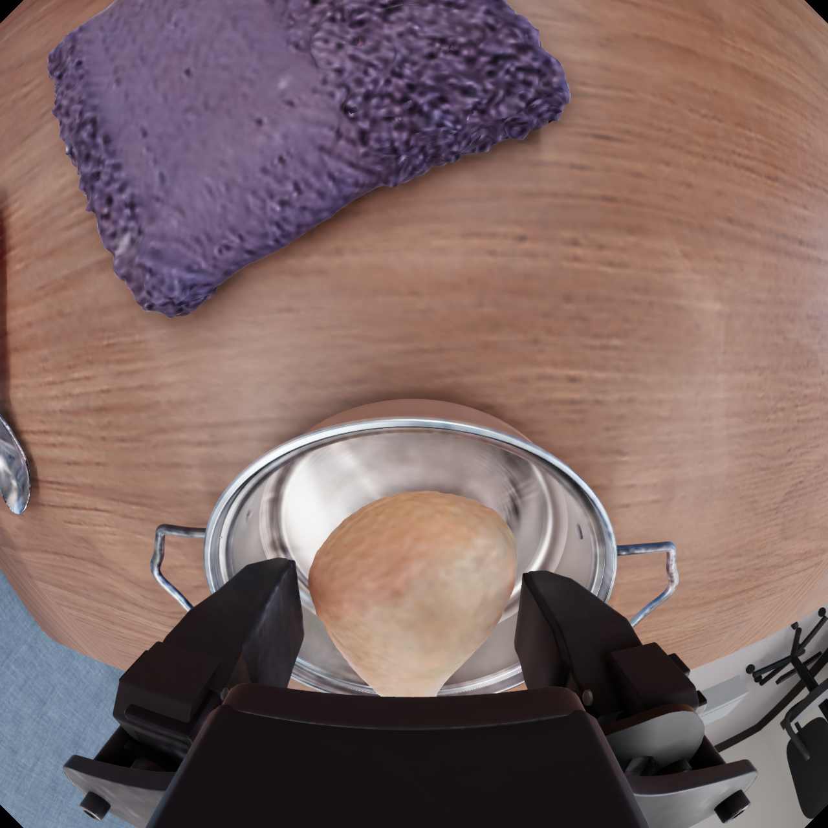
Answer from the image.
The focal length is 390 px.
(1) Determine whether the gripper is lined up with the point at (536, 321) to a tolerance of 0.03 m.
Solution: No
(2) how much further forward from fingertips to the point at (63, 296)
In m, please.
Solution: Approx. 0.005 m
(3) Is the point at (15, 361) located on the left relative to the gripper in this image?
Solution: Yes
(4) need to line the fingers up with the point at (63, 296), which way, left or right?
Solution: Left
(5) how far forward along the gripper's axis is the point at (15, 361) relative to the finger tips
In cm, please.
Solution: Approx. 1.1 cm
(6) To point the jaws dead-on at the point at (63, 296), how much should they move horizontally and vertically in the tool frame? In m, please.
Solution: 0.109 m left and 0.086 m up
